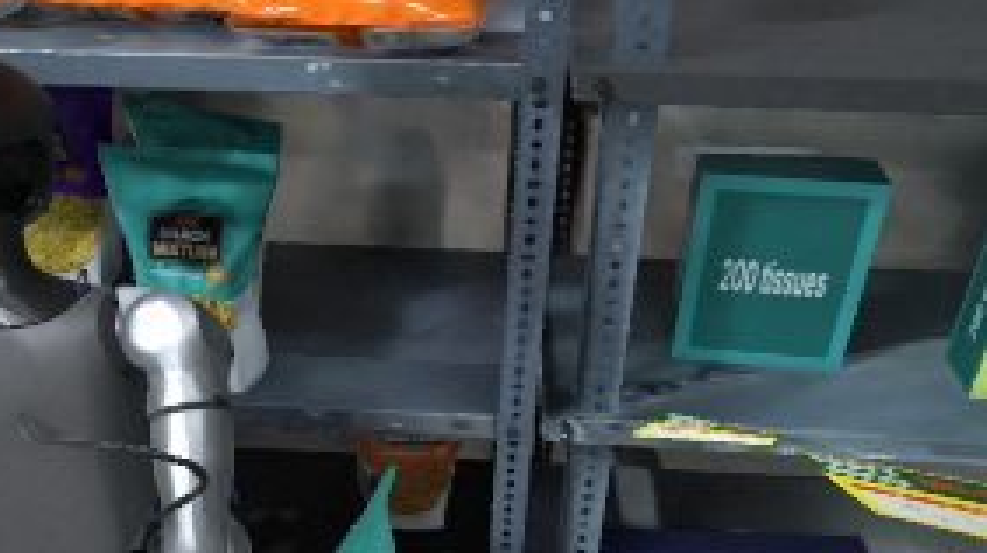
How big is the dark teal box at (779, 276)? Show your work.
Real size ≈ 25.0 cm
Opposite edges: (777, 366), (783, 147)
Size in the image = sqrt((783 - 777)^2 + (366 - 147)^2) = 219 px
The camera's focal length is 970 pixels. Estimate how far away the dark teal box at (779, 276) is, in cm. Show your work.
Depth = focal length * real size / size in the image = 970 * 25.0 / 219 = 110.7 cm
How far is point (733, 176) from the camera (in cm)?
101.5
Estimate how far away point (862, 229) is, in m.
1.026
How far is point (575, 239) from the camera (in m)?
1.384
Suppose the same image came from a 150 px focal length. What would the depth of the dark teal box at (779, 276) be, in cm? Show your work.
Depth = focal length * real size / size in the image = 150 * 25.0 / 219 = 17.1 cm
